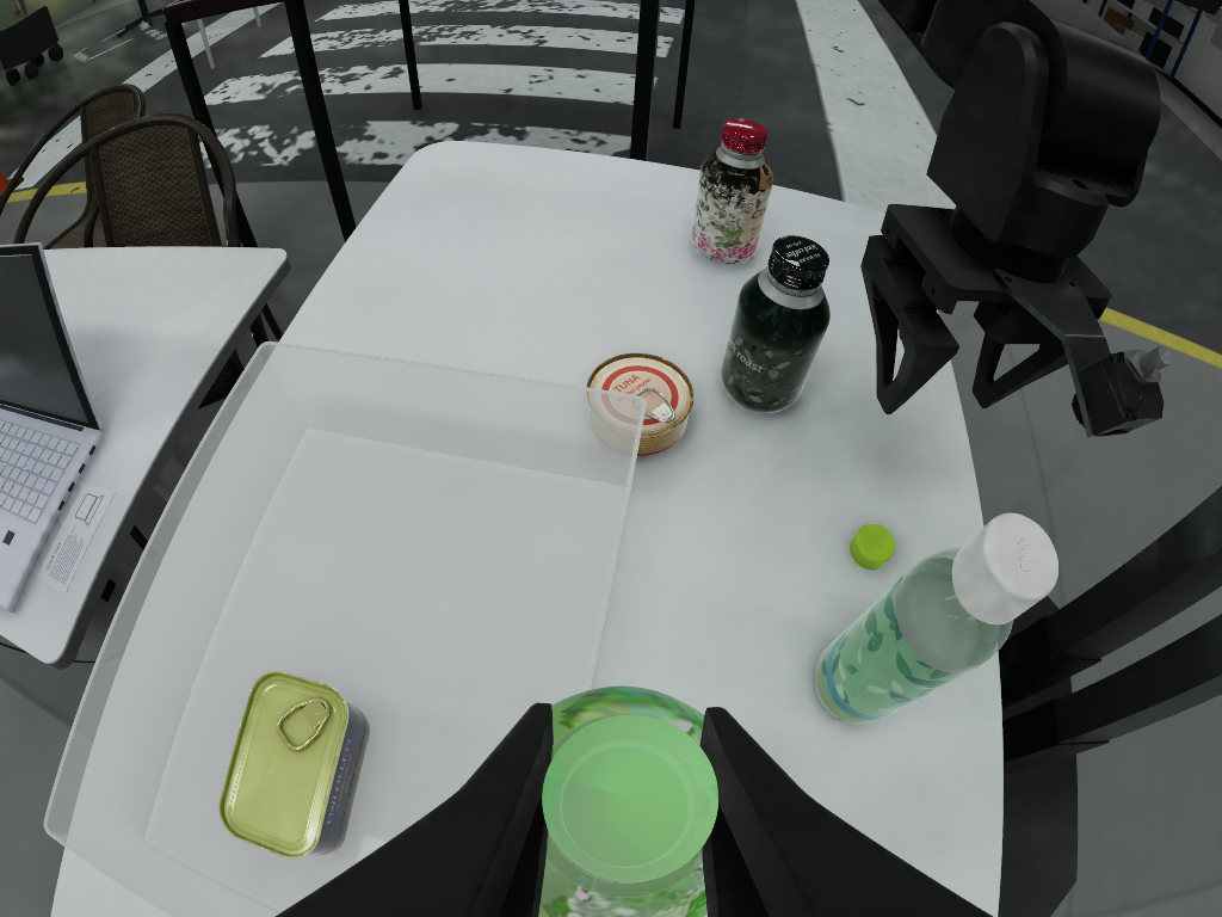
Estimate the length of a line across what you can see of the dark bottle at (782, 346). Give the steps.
True size ≈ 6.3 cm
Opposite edges: (730, 330), (814, 357)
Apparent size = √((814 - 730)² + (357 - 330)²) = 88 px
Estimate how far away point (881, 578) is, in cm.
39.8
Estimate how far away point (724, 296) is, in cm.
54.7
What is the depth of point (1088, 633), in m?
0.480
